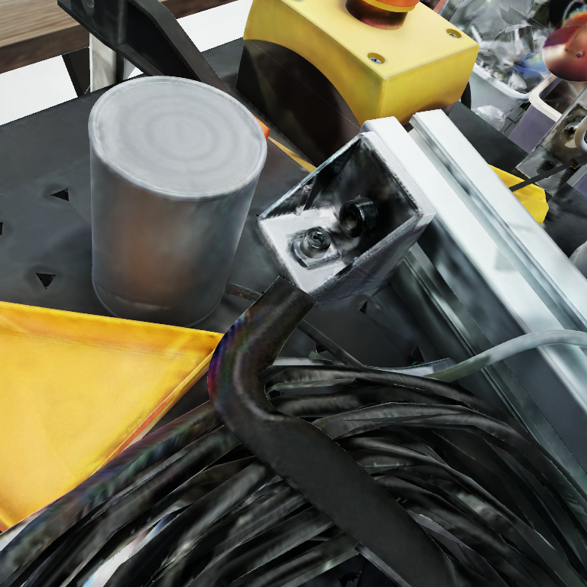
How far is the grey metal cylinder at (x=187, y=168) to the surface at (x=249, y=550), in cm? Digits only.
8.5
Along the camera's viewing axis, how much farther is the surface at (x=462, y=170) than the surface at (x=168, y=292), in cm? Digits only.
4.3
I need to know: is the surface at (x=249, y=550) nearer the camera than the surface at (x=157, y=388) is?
Yes.
